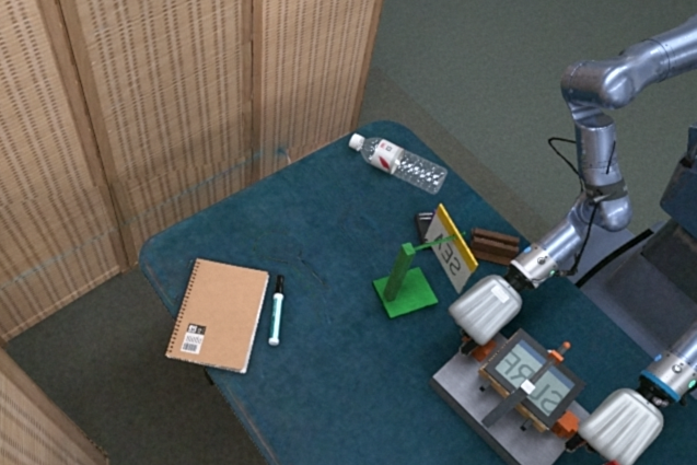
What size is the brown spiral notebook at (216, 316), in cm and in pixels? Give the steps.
Physical span ~ 21.0 cm
Edges: (204, 365), (229, 264)
Span in pixels = sqrt((229 - 204)**2 + (365 - 264)**2) = 104 px
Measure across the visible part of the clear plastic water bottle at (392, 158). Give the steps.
Physical span ~ 20.7 cm
Edges: (358, 142), (443, 183)
Span in pixels = sqrt((443 - 358)**2 + (183 - 142)**2) = 94 px
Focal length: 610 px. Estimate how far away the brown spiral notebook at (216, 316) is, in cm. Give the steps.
Distance = focal length * physical span / span in pixels = 610 * 21.0 / 104 = 123.2 cm
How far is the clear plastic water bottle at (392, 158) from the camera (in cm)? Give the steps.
Distance = focal length * physical span / span in pixels = 610 * 20.7 / 94 = 134.3 cm
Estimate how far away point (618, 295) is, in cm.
139.3
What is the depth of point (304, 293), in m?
1.209
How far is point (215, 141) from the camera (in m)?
1.863
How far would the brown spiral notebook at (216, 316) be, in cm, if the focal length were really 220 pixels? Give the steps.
Distance = focal length * physical span / span in pixels = 220 * 21.0 / 104 = 44.4 cm
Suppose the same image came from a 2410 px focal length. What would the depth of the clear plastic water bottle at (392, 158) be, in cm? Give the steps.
Distance = focal length * physical span / span in pixels = 2410 * 20.7 / 94 = 530.7 cm
